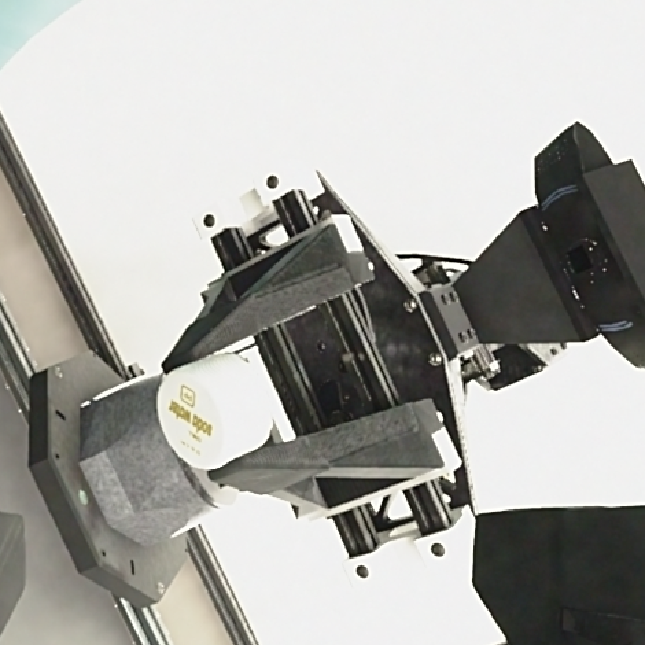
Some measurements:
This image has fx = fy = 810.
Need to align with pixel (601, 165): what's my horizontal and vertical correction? Right 131 millimetres, then up 62 millimetres.
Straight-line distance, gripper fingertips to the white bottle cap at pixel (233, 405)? 98 millimetres.
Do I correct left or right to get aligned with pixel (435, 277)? Right.
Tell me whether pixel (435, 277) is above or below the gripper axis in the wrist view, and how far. Up 16 millimetres.
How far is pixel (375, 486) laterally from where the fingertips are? Right 47 millimetres.
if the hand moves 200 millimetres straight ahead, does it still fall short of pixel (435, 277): Yes.
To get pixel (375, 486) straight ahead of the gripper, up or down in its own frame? Down.
